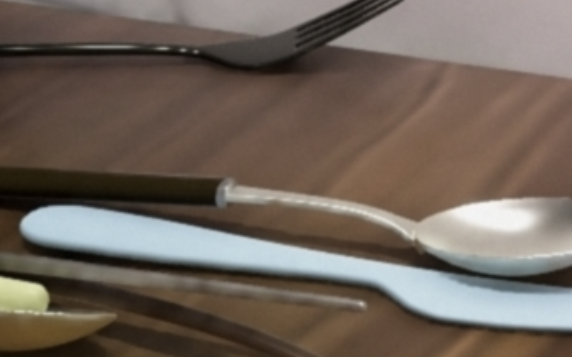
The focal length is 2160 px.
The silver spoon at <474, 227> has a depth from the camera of 0.52 meters.
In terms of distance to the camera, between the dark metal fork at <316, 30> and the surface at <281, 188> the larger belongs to the dark metal fork at <316, 30>.
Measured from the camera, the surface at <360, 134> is 0.59 meters away.
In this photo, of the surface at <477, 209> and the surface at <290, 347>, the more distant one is the surface at <477, 209>.
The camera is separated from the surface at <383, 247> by 0.52 meters.
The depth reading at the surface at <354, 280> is 0.50 meters.
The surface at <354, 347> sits 0.47 meters from the camera.
